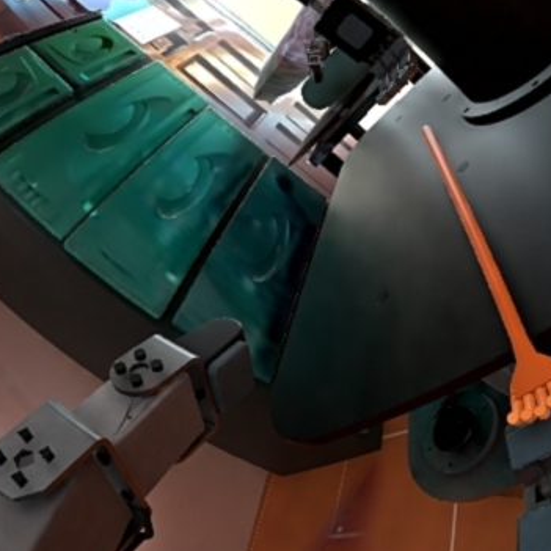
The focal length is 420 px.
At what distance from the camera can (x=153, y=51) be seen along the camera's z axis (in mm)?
1366

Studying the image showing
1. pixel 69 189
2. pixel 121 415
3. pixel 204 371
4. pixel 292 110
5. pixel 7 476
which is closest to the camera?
pixel 7 476

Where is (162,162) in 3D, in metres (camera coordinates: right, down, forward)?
(-0.240, -0.222, 0.823)

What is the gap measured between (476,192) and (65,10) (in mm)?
1569

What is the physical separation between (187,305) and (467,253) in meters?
0.538

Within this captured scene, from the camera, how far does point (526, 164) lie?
0.740 ft

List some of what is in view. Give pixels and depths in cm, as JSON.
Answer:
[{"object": "long orange back scratcher", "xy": [528, 368], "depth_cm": 14.3}]

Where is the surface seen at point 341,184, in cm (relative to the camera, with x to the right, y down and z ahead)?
(9.6, -13.4, 59.5)

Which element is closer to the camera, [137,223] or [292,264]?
[137,223]

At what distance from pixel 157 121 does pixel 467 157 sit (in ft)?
2.461

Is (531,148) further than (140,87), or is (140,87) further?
(140,87)

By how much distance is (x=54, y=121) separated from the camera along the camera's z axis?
69.4 centimetres

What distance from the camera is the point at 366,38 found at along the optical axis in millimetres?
686

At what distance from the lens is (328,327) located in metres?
0.347

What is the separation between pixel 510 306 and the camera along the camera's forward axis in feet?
0.557

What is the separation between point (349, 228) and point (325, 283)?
7.7 centimetres

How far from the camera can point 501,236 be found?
0.214 meters

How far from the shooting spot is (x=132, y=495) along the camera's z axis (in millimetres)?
108
